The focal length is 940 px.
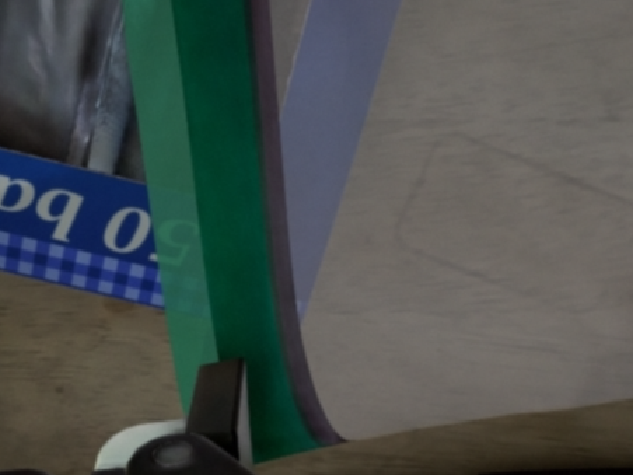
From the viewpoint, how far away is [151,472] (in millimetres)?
109

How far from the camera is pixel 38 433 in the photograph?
321 millimetres

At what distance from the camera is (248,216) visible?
0.450ft

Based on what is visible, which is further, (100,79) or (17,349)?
(17,349)

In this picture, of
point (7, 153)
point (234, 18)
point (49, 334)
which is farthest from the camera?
point (49, 334)

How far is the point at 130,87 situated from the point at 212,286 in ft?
0.303

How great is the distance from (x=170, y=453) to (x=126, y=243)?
10.3cm

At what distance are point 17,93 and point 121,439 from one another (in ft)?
0.375

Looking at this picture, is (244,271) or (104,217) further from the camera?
(104,217)

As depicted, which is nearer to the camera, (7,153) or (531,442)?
(7,153)

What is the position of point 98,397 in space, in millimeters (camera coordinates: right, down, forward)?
(-74, 54, 317)

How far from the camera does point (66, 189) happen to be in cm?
20.3

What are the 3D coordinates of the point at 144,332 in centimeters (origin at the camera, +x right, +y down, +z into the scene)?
(-5.7, 3.1, 30.8)

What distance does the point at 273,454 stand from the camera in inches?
5.79

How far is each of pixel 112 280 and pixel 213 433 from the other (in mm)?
99

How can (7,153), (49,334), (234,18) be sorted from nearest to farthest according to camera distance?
1. (234,18)
2. (7,153)
3. (49,334)

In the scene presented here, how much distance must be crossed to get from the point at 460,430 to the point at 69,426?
5.30 inches

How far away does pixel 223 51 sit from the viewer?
0.426 feet

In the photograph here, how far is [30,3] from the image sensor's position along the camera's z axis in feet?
0.683

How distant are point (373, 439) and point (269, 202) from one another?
20.3 centimetres

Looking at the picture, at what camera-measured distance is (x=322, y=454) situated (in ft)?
1.071

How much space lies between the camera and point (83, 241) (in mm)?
208

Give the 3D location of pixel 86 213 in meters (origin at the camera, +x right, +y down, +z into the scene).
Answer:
(-0.051, -0.005, 0.205)
